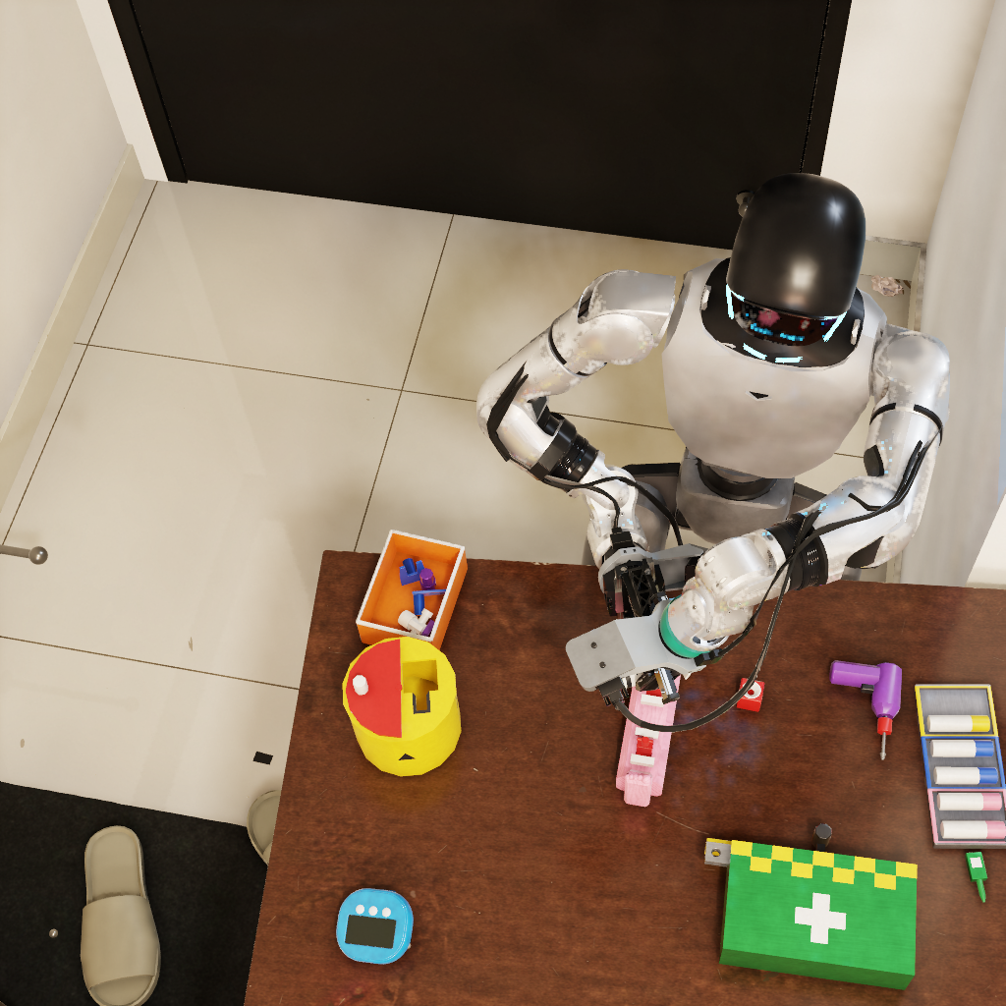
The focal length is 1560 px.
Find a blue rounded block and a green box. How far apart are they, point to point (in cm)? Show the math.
Blue rounded block: pixel (371, 918), depth ≈ 155.0 cm
Green box: pixel (872, 922), depth ≈ 149.9 cm
Gap in the image plane ≈ 48.5 cm
Depth gap = 155.0 − 149.9 = 5.1 cm
Straight-line distance = √(gap in the image plane² + depth gap²) = √(48.5² + 5.1²) = 48.8 cm
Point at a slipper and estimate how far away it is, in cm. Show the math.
Position in the image: (115, 918)
Opposite edges: (82, 916), (153, 916)
Size in pixels = 153 − 82 = 71 px
Physical size ≈ 10.1 cm
Distance = focal length × physical size / size in pixels = 1560 × 10.1 / 71 = 221.9 cm
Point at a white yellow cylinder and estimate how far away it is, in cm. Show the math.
Position in the image: (951, 723)
Opposite edges: (927, 723), (990, 723)
Size in pixels = 990 − 927 = 63 px
Physical size ≈ 6.4 cm
Distance = focal length × physical size / size in pixels = 1560 × 6.4 / 63 = 158.5 cm
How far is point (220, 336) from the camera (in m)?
2.907
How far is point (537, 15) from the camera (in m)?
2.558
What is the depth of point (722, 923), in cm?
155.3
